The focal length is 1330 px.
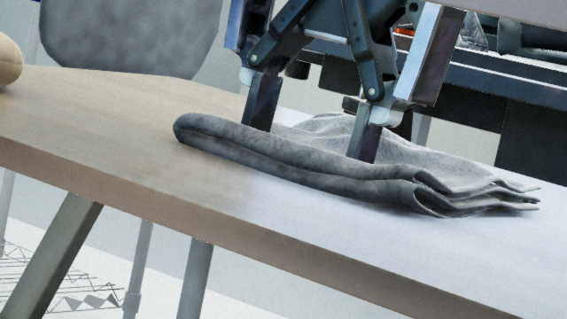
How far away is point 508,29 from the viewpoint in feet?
4.018

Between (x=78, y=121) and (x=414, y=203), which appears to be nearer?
(x=414, y=203)

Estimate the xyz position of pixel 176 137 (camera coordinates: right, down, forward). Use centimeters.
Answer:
(-6.3, -1.3, 78.4)

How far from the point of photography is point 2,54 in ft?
2.720

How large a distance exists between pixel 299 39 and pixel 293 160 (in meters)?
0.090

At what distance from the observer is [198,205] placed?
0.604 metres

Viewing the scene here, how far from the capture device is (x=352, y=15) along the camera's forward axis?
73.9cm

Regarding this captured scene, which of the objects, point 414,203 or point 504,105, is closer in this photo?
point 414,203

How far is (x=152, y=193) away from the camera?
619 millimetres

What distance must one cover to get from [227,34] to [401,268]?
27.4cm

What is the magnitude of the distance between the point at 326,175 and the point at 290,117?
0.338 m

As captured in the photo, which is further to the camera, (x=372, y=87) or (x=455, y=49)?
(x=455, y=49)

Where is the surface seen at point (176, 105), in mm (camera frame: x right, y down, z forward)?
(-78, -39, 965)

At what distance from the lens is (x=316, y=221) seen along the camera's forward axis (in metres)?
0.624

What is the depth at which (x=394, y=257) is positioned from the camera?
0.579 metres

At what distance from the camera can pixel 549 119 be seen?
1.166m

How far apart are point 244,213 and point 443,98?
668 mm
